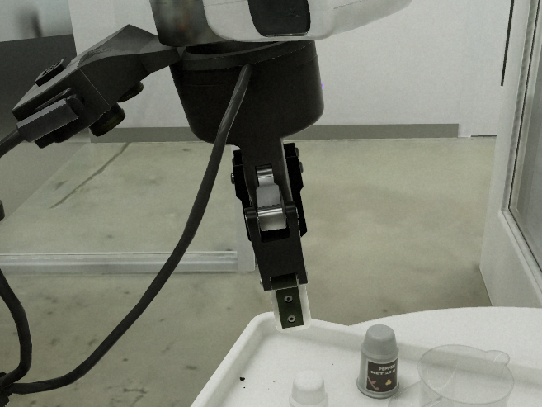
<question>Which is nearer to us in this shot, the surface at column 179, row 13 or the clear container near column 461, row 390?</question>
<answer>the surface at column 179, row 13</answer>
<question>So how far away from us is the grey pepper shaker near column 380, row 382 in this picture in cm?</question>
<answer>61.9 centimeters</answer>
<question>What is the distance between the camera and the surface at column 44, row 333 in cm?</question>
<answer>201.5 centimeters</answer>
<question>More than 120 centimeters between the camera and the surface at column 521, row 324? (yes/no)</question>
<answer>no</answer>
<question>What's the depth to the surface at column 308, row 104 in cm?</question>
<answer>31.2 centimeters</answer>
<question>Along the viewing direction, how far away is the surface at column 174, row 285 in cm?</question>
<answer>228.4 centimeters</answer>
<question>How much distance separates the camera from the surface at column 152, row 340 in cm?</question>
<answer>196.5 centimeters</answer>
